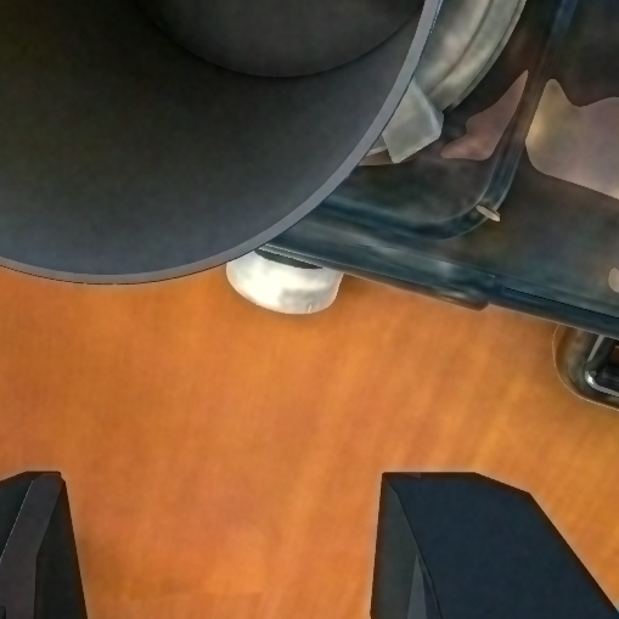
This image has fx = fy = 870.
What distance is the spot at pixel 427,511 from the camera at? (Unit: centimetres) Roughly 8 centimetres.
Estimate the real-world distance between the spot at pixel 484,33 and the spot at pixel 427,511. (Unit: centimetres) Roughly 9 centimetres.
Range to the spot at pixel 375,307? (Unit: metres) Roughly 0.23 metres.
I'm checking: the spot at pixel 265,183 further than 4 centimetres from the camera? Yes.
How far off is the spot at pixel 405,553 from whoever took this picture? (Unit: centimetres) Roughly 8 centimetres.
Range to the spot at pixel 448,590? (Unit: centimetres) Roughly 7 centimetres.
